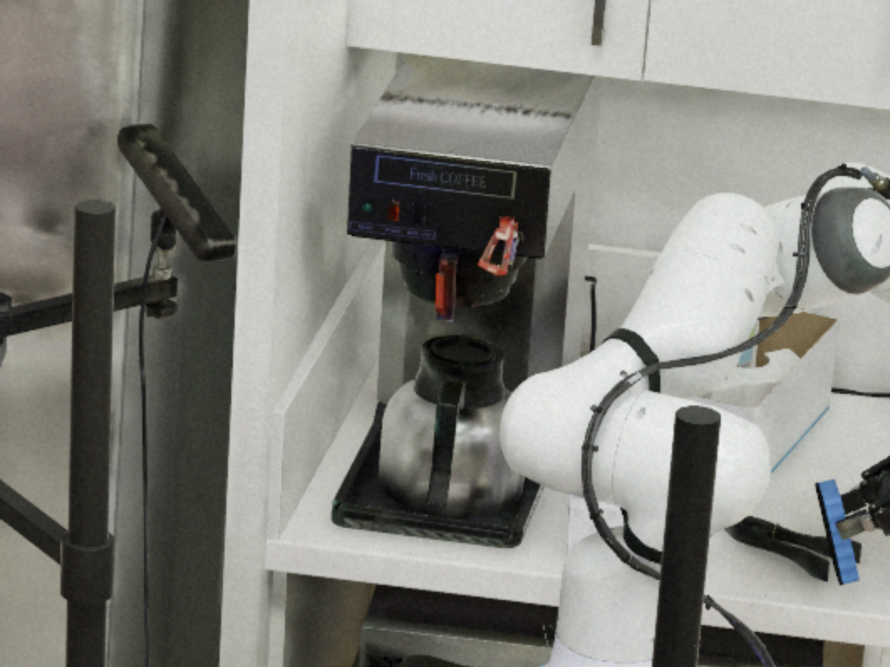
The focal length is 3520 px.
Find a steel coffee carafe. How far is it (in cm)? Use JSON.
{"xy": [451, 438], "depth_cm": 384.1}
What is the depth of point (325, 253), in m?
4.019
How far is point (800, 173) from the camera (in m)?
4.297
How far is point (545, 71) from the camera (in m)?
4.037
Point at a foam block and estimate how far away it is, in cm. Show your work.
Pixel: (847, 570)
Edge pixels: (825, 481), (849, 582)
Span in pixels = sqrt((849 - 825)**2 + (582 - 481)**2) = 104 px
Real span ~ 11.3 cm
Distance = focal length * real span / span in pixels = 3520 * 11.3 / 104 = 382.5 cm
